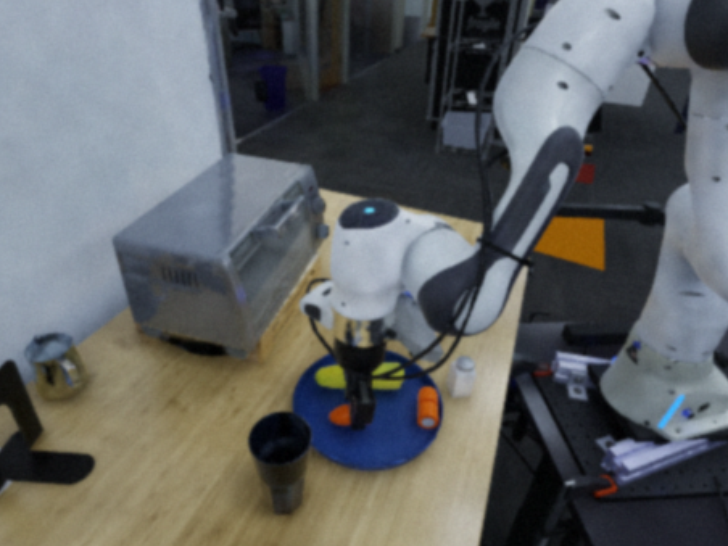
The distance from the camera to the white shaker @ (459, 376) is 79.3 centimetres.
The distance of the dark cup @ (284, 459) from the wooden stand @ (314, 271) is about 46.5 centimetres.
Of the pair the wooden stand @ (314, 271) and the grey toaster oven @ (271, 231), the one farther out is the wooden stand.
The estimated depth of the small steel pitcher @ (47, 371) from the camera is 73.4 centimetres.
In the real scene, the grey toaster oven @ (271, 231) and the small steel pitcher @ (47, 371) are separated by 40.7 centimetres, point to point.
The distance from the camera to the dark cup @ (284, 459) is 65.5 centimetres.
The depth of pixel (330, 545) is 61.2 centimetres.
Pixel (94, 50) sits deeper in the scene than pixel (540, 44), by 33.3 centimetres.
